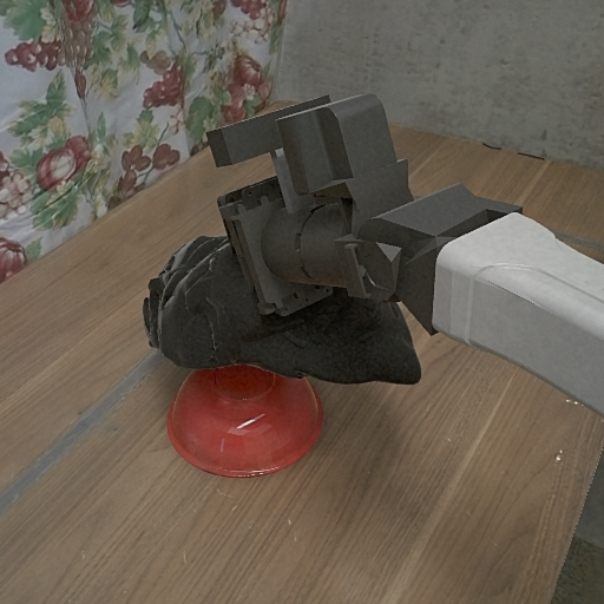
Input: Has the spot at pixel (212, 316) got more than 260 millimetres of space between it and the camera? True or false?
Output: true
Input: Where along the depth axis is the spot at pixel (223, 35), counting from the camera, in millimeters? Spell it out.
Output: one thousand two hundred fifty-seven millimetres
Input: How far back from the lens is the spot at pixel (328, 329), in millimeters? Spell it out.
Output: five hundred ninety-nine millimetres
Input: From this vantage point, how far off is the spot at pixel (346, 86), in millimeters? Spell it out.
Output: one thousand three hundred sixty-seven millimetres
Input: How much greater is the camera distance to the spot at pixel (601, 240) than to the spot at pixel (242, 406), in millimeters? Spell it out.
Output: three hundred twenty millimetres
